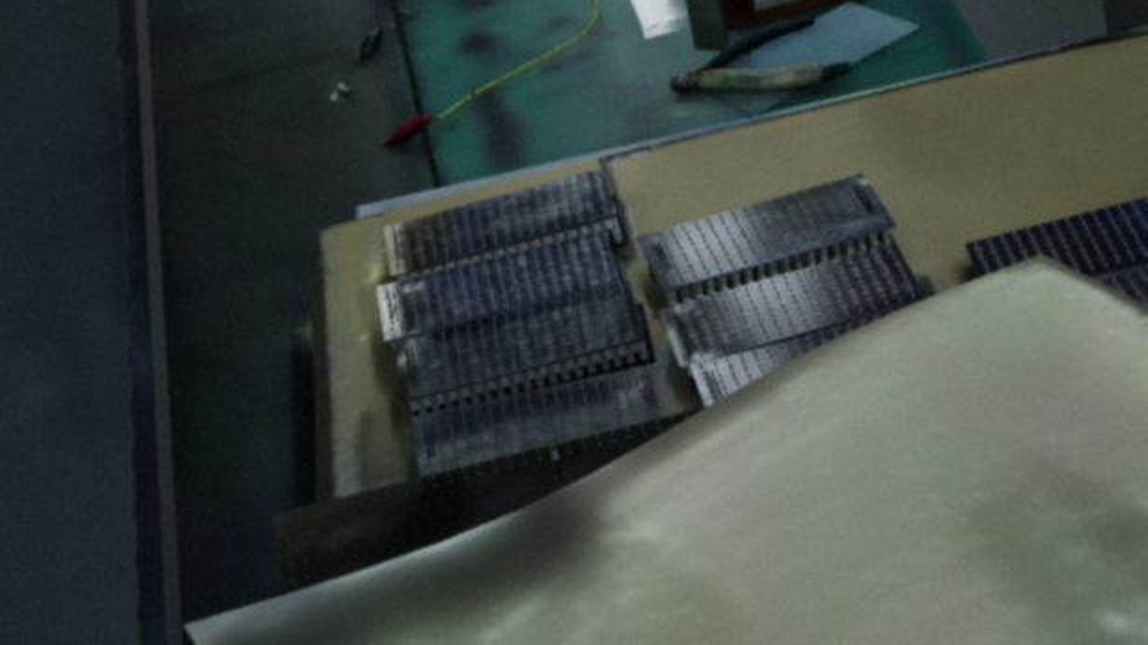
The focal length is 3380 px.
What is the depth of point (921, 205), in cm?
192.1
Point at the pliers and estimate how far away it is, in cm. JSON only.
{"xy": [813, 73], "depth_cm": 214.7}
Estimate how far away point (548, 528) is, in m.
1.503
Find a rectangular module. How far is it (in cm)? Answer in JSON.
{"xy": [789, 220], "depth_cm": 189.3}
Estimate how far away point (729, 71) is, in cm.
216.9
